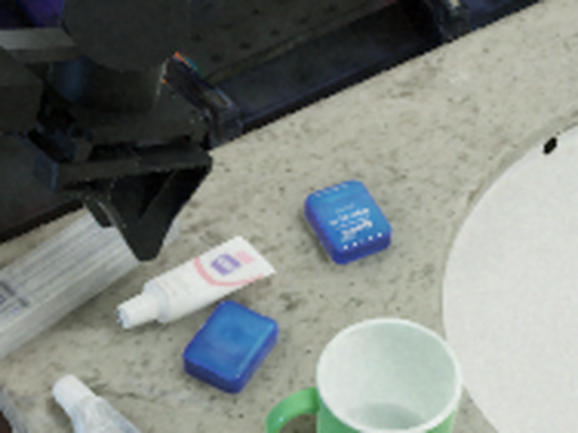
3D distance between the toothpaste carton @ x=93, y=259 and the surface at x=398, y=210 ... 19.9 cm
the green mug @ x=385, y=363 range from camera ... 91.3 cm
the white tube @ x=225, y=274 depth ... 100.5 cm
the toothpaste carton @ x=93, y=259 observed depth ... 98.5 cm
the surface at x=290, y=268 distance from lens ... 102.3 cm
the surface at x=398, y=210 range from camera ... 105.6 cm
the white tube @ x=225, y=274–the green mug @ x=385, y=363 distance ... 13.8 cm
